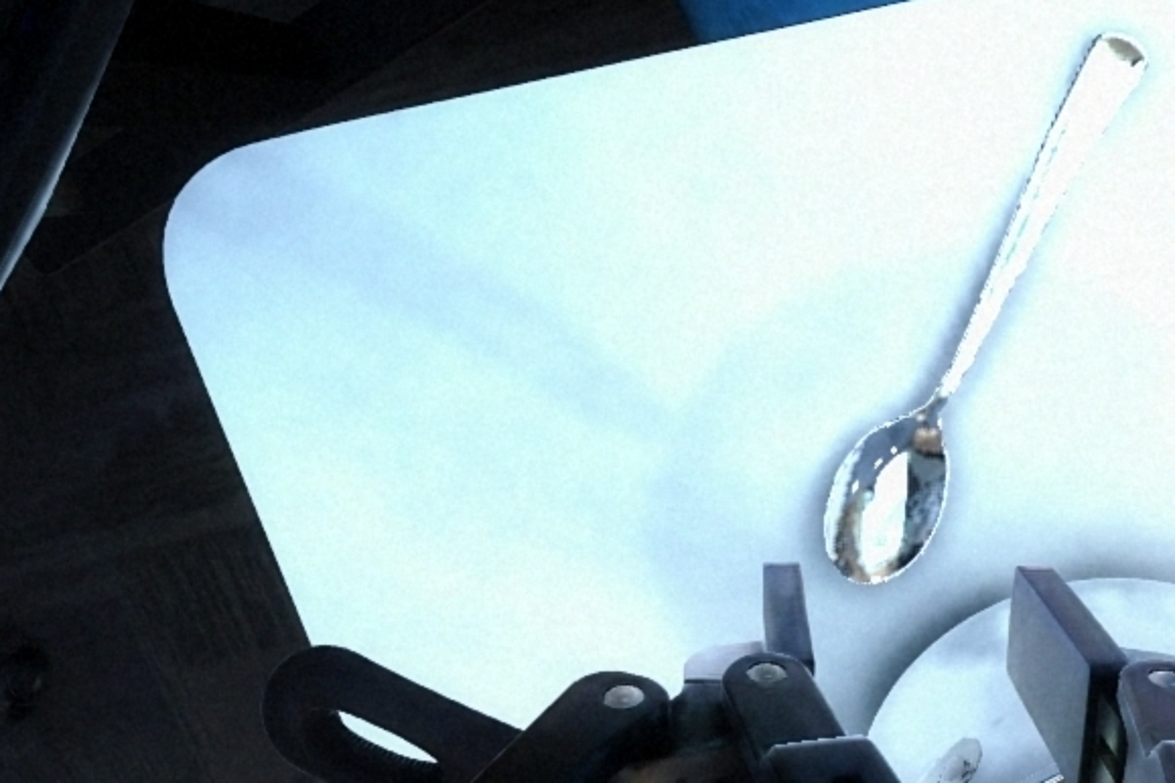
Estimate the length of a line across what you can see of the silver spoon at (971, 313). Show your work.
True size: about 17.1 cm
Edges: (850, 579), (1100, 34)
Apparent size = sqrt((1100 - 850)^2 + (579 - 34)^2) = 600 px
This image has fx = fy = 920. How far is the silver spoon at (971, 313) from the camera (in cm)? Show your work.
Distance from the camera = focal length * true size / apparent size = 920 * 17.1 / 600 = 26.2 cm
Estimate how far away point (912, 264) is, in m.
0.27
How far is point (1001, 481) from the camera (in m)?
0.29
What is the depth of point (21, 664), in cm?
99.3
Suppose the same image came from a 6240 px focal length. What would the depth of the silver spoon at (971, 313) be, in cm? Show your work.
Distance from the camera = focal length * true size / apparent size = 6240 * 17.1 / 600 = 177.8 cm
